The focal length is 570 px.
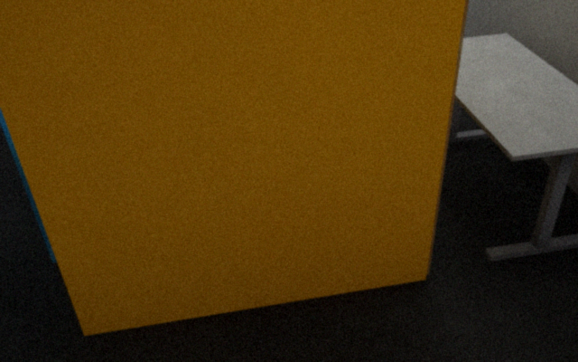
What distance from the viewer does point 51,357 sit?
2.709 m

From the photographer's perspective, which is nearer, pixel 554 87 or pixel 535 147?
pixel 535 147

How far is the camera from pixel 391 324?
9.180 feet

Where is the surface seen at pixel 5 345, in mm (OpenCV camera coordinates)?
(-1374, 795, 2781)

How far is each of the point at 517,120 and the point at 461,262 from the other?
812mm

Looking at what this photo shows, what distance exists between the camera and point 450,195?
3.618m

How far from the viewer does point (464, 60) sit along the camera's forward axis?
11.587 feet

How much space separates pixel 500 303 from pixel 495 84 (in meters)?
1.221

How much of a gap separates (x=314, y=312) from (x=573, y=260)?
1456 millimetres

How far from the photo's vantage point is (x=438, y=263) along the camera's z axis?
10.261 feet

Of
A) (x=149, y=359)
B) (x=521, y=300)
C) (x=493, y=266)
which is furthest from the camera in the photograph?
(x=493, y=266)

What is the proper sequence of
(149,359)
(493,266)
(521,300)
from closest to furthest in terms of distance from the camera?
(149,359), (521,300), (493,266)

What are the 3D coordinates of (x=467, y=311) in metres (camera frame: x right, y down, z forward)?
(0.886, 0.648, 2.846)

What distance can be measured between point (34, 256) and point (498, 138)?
2.611 metres

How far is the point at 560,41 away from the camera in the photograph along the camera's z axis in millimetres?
3418

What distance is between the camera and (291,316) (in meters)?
2.863

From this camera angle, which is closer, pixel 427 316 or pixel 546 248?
pixel 427 316

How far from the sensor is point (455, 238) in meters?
3.290

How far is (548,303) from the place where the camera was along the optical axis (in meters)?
2.869

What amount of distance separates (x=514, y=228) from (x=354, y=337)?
4.124 feet

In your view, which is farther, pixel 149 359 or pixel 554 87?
pixel 554 87

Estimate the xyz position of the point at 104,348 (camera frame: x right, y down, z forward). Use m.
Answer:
(-0.884, 0.801, 2.741)

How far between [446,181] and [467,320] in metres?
1.176
